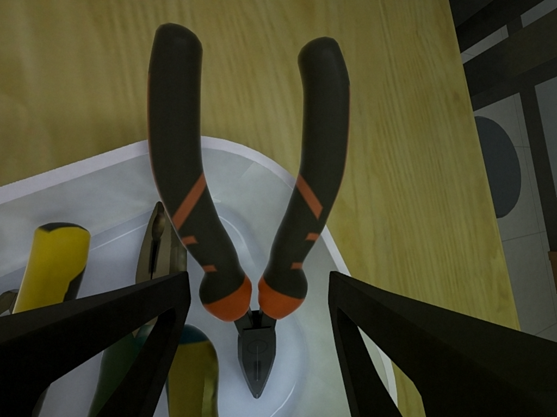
My fingers vs the spot at pixel (287, 201): how far apart, left to right (cm)? Number only. Count right as positive.
+1.1

Where does the spot at pixel (287, 201) lie vertically with respect to the gripper's line of approach, according to the wrist camera (cm)? Number only. Count up as positive.
+2.9

How far across, left or right, is the spot at pixel (536, 39) from the jaws (cm)? Number only. Positive means right.
+27.7

What's the left-right separation from the fingertips to the spot at pixel (326, 369) (cm)? Number only. Count right as positive.
+3.4

Tell me the distance from the viewpoint to the spot at pixel (536, 39). (in cm) Number only.
26.7

What is the up/down distance the TCP must travel in the tool frame to align with the spot at pixel (536, 39) (cm)? Number only. Positive means up.
+15.2

